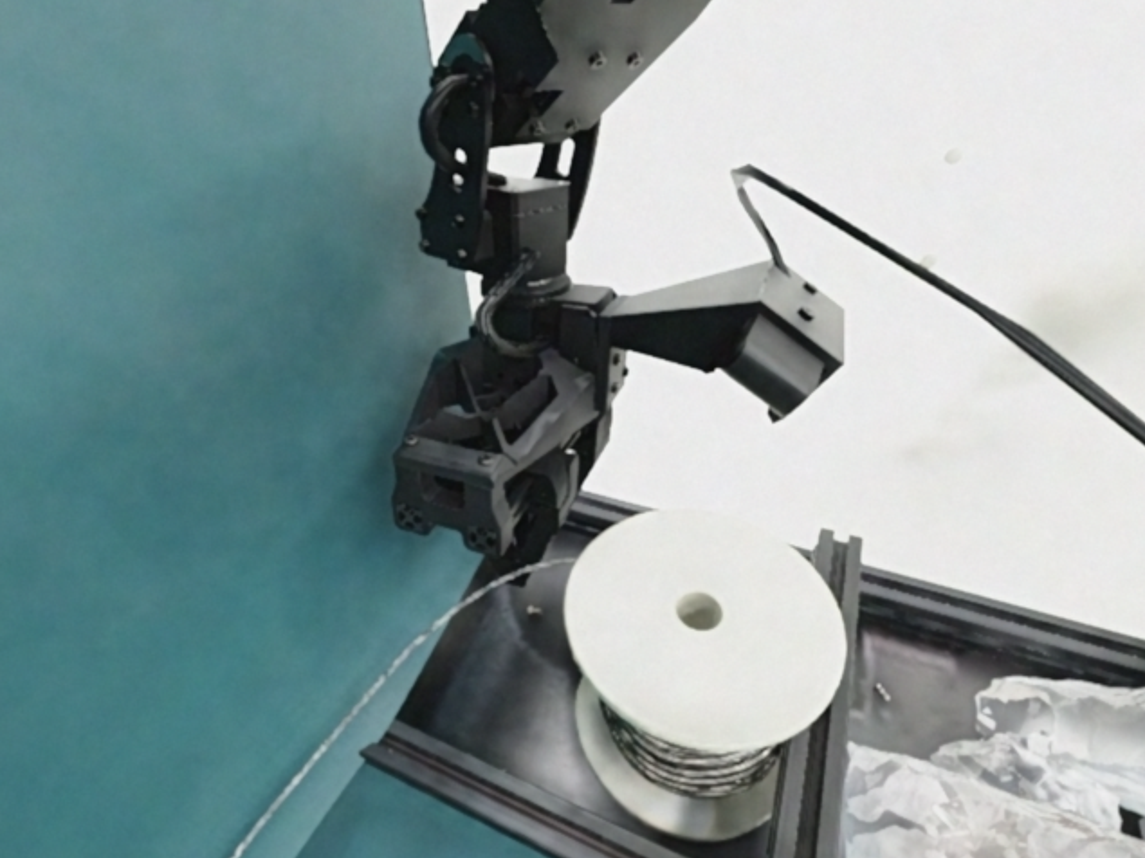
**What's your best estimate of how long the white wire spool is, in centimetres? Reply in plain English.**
The true length of the white wire spool, not its pixel size, is 12.9 cm.

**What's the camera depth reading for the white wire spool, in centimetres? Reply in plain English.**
In this image, the depth of the white wire spool is roughly 24.2 cm.

